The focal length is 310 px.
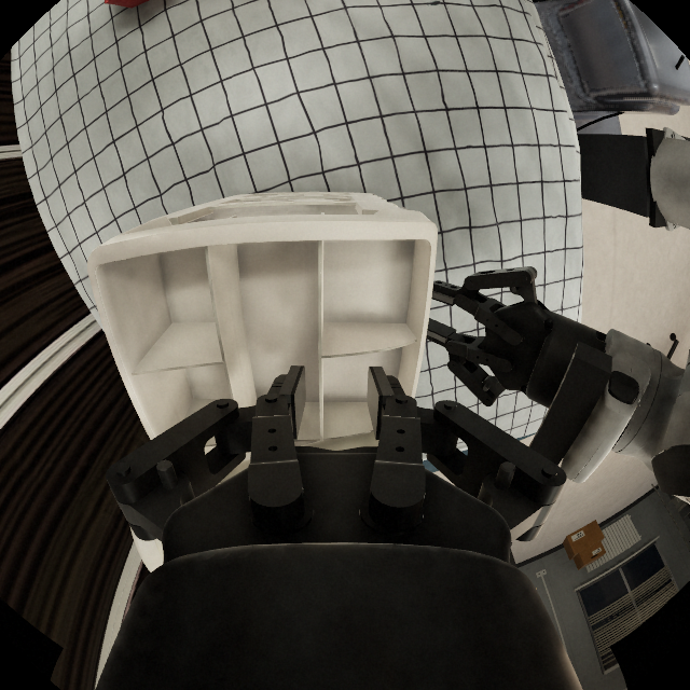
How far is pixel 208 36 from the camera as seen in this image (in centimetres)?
19.1

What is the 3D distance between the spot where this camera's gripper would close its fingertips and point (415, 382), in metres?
0.048

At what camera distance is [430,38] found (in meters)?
0.207

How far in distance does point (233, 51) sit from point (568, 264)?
50.7 cm

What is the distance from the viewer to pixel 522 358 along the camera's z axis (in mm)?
225

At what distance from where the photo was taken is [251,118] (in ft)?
0.838

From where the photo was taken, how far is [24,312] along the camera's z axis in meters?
0.368

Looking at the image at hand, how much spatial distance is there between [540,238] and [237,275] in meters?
0.378

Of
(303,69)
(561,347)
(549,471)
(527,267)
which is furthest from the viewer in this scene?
(303,69)

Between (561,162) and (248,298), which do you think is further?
(561,162)

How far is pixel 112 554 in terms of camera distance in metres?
0.443

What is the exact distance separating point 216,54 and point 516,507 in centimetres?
43.1

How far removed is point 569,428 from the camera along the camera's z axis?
0.488 ft

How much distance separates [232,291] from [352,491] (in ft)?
0.377

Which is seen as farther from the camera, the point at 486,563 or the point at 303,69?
the point at 303,69

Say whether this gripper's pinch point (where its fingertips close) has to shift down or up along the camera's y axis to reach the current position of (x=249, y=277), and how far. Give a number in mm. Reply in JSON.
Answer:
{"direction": "up", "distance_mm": 58}

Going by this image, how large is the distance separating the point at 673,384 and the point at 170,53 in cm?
55.3

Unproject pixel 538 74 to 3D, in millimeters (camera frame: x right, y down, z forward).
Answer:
(234, -327, 216)

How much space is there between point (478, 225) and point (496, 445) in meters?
0.312

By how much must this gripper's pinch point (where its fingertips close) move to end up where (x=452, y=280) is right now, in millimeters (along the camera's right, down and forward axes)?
(139, -102, 209)

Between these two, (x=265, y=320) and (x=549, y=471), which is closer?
(x=549, y=471)

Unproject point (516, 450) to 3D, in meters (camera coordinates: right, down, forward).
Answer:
(0.054, 0.033, 0.082)

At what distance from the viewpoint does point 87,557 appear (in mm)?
367

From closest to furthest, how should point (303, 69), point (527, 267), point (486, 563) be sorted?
1. point (486, 563)
2. point (527, 267)
3. point (303, 69)

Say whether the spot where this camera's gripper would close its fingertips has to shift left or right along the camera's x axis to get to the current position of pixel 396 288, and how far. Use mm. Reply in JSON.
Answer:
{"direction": "right", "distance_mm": 33}

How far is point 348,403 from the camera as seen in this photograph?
206 mm

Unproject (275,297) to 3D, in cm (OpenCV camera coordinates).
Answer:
(-3.8, -2.6, 16.6)
